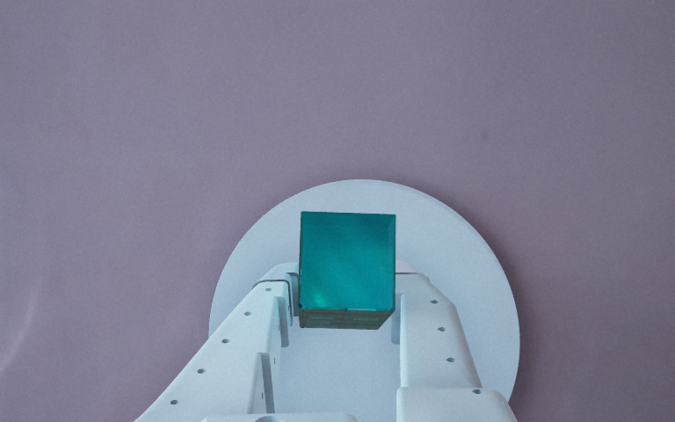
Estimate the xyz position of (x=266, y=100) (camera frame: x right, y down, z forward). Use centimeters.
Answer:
(-2.2, -3.4, 24.1)

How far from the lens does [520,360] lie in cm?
22.8

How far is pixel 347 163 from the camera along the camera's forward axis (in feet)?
0.78

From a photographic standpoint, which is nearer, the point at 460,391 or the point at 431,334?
the point at 460,391

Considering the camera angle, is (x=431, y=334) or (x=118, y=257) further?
(x=118, y=257)

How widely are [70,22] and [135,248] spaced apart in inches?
2.93

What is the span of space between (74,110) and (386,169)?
9.5 cm

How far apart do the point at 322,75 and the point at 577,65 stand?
0.09m

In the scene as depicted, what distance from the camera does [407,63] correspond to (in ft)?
0.82

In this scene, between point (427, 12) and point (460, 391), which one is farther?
point (427, 12)

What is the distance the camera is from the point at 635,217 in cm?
24.5

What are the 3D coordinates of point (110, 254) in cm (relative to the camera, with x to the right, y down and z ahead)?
(-6.5, 1.2, 22.2)

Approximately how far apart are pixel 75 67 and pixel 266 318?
118 millimetres

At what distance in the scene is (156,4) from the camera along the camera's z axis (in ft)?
0.80

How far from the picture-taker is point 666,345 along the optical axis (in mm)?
235

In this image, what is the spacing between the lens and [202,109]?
0.779 ft

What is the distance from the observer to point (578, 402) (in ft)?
0.74
